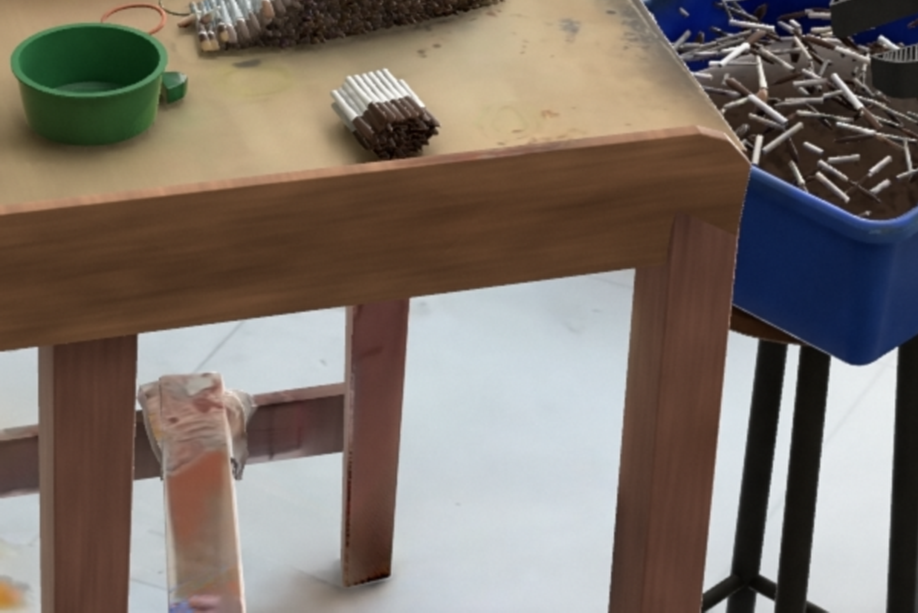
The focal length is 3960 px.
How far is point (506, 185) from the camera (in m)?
2.500
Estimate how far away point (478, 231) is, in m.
2.515
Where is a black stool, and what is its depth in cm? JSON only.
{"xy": [759, 419], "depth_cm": 311.4}
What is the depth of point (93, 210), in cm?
240.3
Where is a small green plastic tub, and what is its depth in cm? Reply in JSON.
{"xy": [63, 94], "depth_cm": 250.6}
